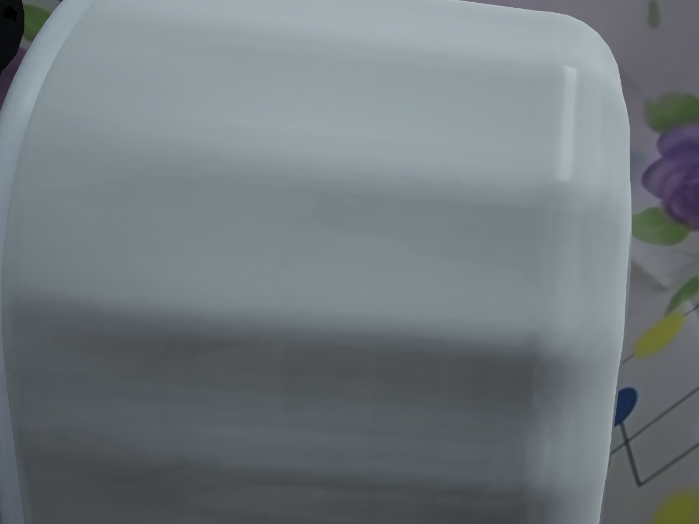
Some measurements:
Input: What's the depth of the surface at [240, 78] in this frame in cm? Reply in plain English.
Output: The estimated depth of the surface at [240, 78] from the camera is 6.9 cm.
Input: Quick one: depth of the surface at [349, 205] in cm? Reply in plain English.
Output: The camera sees the surface at [349, 205] at a depth of 6.4 cm.
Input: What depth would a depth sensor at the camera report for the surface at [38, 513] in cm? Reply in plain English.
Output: The surface at [38, 513] sits 7.1 cm from the camera.
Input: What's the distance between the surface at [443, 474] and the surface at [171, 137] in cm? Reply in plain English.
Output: The direct distance between the surface at [443, 474] and the surface at [171, 137] works out to 4.5 cm.
